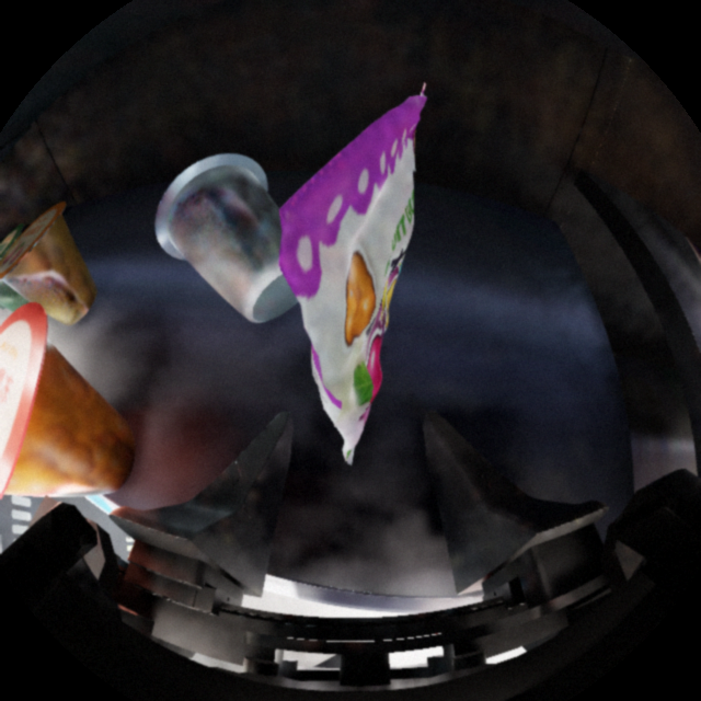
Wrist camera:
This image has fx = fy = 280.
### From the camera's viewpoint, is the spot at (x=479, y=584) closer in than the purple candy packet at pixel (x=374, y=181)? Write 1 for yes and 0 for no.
0

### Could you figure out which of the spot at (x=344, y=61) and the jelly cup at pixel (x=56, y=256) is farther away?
spot at (x=344, y=61)

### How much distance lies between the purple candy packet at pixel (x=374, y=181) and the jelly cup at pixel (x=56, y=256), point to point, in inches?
9.4

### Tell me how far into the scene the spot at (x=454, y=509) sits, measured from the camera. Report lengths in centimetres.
8.3

